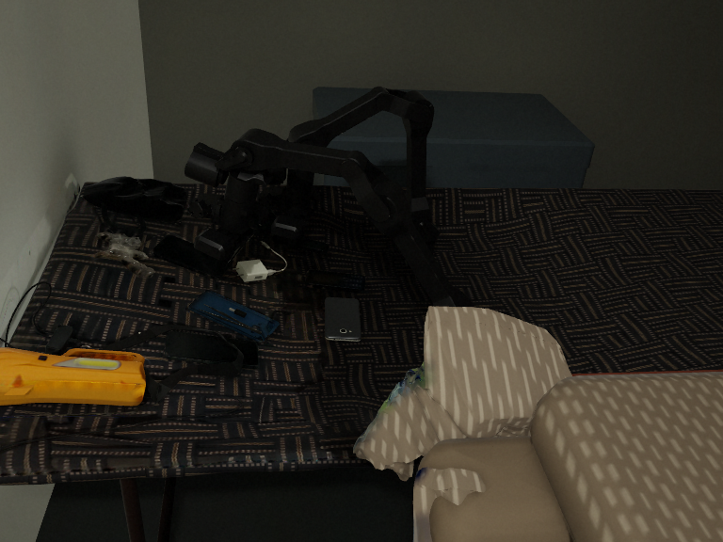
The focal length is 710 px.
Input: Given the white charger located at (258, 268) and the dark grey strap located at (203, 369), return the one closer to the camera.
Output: The dark grey strap.
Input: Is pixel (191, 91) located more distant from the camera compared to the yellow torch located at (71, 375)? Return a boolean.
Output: True
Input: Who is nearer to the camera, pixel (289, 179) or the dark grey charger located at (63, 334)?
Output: The dark grey charger located at (63, 334).
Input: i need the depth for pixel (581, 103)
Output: About 289 cm.
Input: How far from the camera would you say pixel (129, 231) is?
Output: About 158 cm.
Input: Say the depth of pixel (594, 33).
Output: About 274 cm.
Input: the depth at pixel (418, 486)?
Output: About 76 cm.
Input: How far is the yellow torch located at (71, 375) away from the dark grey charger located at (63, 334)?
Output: About 16 cm.
